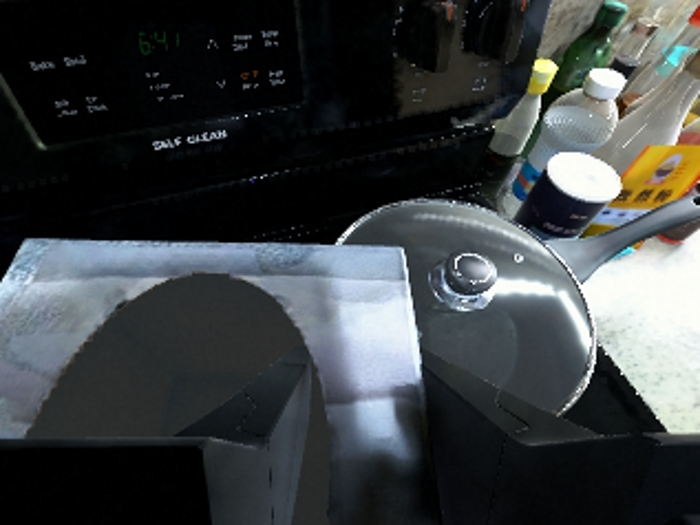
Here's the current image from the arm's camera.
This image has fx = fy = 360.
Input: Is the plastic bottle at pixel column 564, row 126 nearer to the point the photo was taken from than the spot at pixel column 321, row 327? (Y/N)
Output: N
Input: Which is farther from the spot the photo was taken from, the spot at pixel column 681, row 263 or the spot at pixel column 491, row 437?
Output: the spot at pixel column 681, row 263
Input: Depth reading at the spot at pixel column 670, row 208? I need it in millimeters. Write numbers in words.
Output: four hundred twenty-five millimetres
